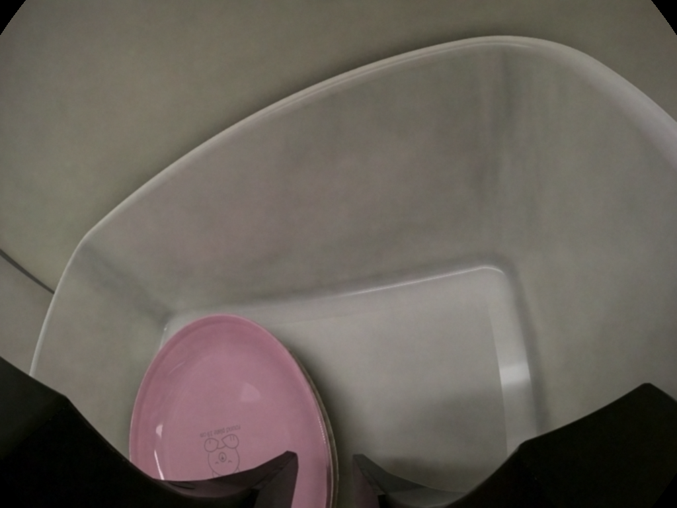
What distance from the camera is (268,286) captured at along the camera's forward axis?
0.201m

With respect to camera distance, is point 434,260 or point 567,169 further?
point 434,260

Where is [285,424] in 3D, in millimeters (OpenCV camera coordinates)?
(-31, 102, 143)

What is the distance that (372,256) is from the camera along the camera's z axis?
0.167 m

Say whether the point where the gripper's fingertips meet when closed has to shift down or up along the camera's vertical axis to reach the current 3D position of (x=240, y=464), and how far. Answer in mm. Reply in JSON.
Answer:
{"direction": "down", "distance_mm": 56}

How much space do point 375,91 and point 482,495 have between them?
0.116 meters

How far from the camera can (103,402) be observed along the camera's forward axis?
167 millimetres

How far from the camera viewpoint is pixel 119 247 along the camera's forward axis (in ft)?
0.600

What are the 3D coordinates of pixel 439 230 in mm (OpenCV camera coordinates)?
(56, -13, 147)

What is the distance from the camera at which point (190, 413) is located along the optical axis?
0.177m

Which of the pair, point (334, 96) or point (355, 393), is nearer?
point (334, 96)

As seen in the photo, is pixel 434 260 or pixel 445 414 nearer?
pixel 445 414

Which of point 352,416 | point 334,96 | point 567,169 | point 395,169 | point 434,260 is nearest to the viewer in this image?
point 567,169

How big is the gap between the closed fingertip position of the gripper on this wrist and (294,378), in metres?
0.057

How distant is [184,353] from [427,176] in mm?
222

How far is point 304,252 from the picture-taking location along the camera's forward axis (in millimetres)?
168

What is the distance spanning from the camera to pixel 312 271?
183mm

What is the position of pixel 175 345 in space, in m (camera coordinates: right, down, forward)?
(-0.136, 0.076, 0.195)

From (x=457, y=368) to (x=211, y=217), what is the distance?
165 millimetres

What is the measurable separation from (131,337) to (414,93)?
0.311 meters

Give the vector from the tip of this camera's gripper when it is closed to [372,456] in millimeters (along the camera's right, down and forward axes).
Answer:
(24, 31, 29)

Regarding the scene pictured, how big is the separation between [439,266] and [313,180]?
0.096 meters

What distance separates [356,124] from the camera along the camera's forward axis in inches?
4.17

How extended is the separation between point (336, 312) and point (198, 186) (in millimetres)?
119

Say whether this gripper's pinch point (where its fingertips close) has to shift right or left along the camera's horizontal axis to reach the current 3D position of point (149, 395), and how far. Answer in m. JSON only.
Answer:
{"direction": "left", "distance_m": 0.161}

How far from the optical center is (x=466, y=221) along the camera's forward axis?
14.0 centimetres

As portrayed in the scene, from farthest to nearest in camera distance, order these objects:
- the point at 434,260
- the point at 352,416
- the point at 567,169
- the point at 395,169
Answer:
the point at 434,260, the point at 352,416, the point at 395,169, the point at 567,169
